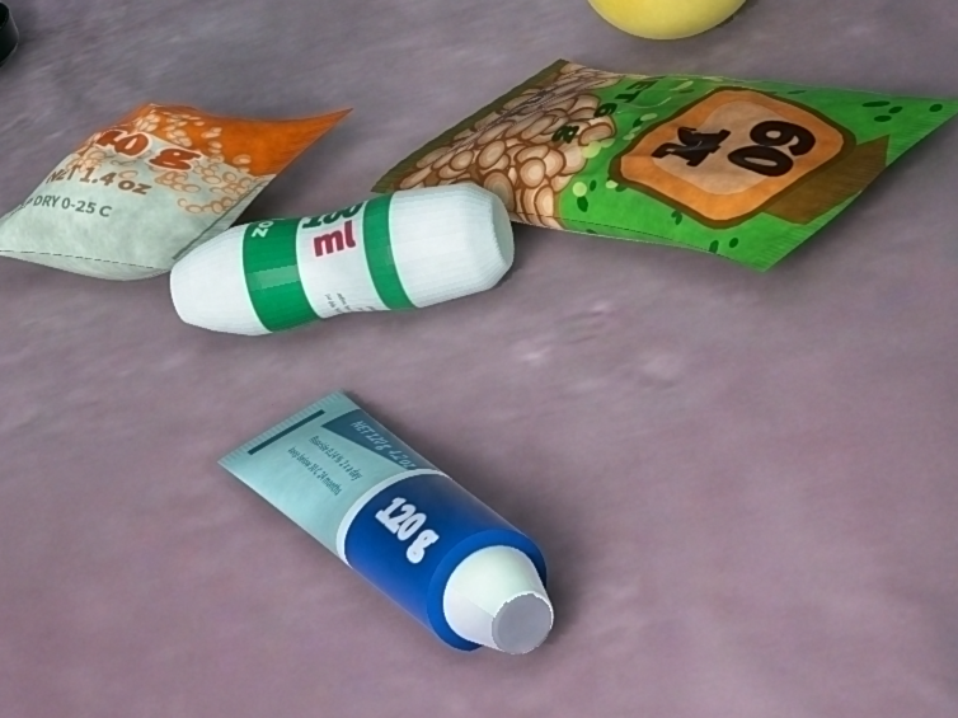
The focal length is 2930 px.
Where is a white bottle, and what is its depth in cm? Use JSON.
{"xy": [295, 259], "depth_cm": 97.8}
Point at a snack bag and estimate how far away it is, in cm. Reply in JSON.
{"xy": [572, 165], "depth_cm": 99.7}
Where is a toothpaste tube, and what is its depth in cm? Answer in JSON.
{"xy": [332, 453], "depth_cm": 89.3}
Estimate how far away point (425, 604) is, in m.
0.798
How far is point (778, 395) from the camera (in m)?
0.880
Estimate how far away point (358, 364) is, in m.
0.968
